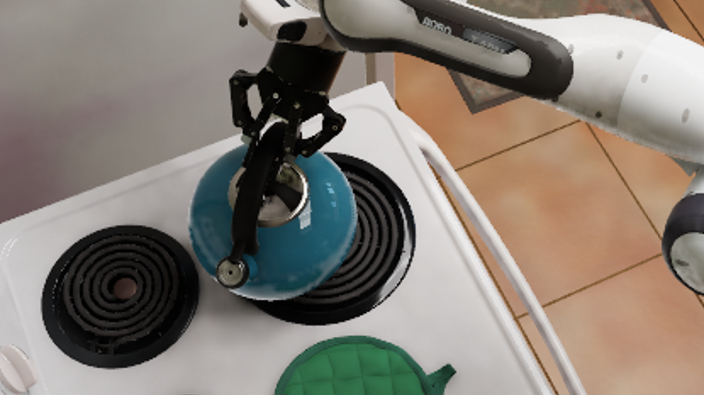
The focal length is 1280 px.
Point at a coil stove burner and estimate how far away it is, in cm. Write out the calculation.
Location: (122, 287)
Endpoints: (81, 327), (161, 247)
Size in the image = √((161 − 81)² + (327 − 247)²) = 113 px
Real size ≈ 13.7 cm
Depth = focal length × real size ÷ size in the image = 1280 × 13.7 ÷ 113 = 155.2 cm
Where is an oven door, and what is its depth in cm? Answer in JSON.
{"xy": [540, 319], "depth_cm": 164.2}
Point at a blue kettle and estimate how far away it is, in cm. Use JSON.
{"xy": [331, 226], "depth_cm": 149.6}
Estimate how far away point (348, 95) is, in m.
1.745
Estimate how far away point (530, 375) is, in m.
1.530
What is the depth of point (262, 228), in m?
1.469
